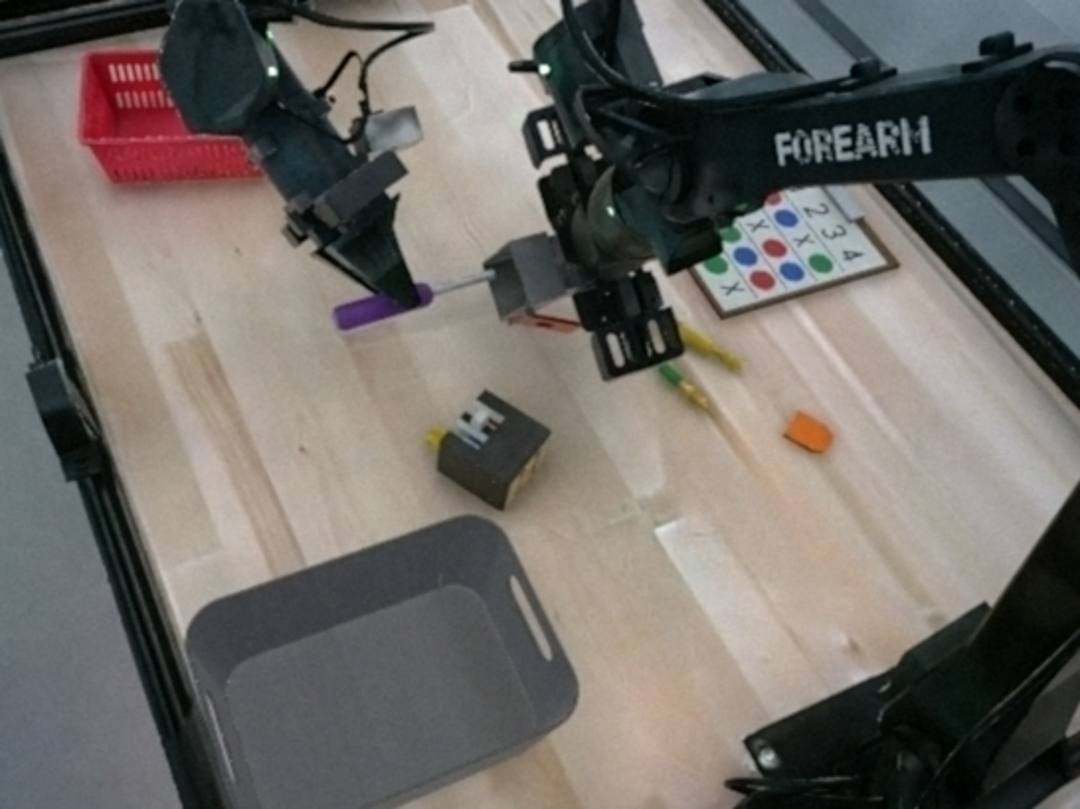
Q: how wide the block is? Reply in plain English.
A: The span of the block from edge to edge is 61 mm.
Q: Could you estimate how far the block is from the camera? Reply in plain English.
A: From the lens, the block is about 639 mm away.
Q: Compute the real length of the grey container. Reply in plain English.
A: At its longest, the grey container measures roughly 201 mm.
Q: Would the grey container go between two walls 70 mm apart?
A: no
